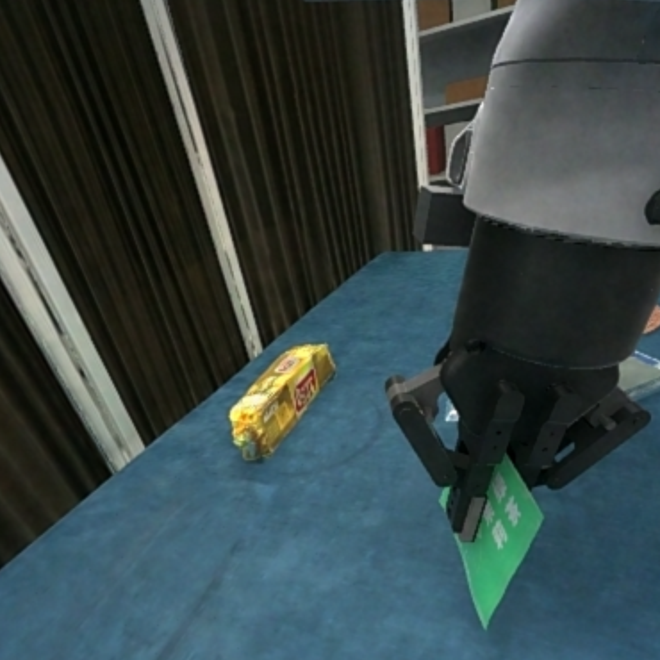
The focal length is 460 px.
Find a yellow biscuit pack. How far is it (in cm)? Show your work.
Position in the image: (282, 393)
Edge pixels: (258, 380), (302, 415)
Size in pixels = √((302 - 258)² + (415 - 380)²) = 56 px
Physical size ≈ 6.6 cm
Depth = focal length · physical size / size in pixels = 460 · 6.6 / 56 = 54.2 cm
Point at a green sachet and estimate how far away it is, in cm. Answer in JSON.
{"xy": [493, 568], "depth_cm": 23.7}
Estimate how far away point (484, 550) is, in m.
0.25
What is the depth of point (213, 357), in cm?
88.0
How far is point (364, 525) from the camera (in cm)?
38.4
